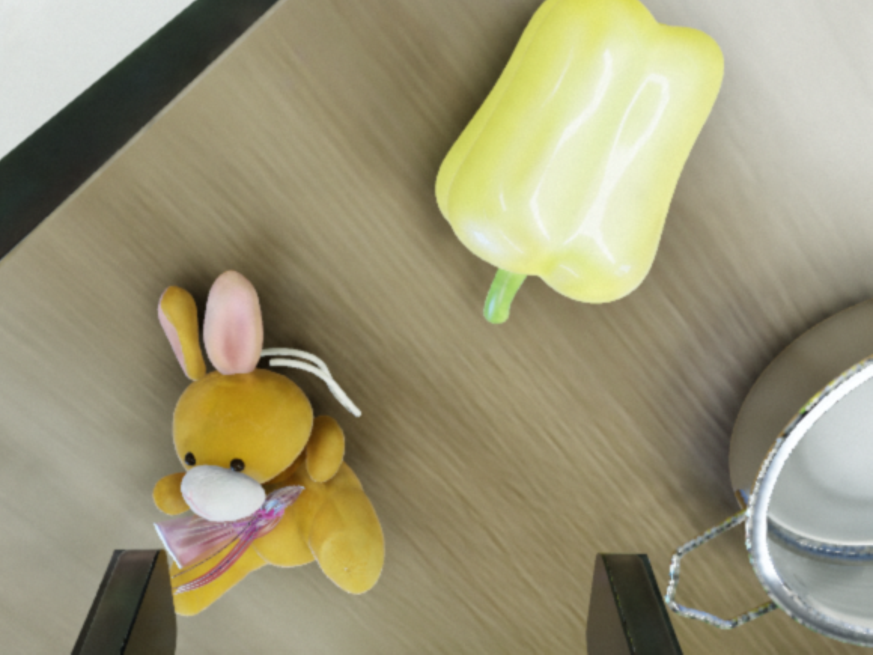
forward gap from the gripper tips along the gripper's axis to the orange plush toy at 312,512 (inches)	2
claw alignment to point 262,48 (inches)	left 1, then up 3
pre-approach gripper alignment for the yellow pepper (inches)	right 1, then up 2
point 107,408 left or right of hand	left
the orange plush toy at 312,512 left/right of gripper	left
lateral correction for point 774,499 (inches)	right 4
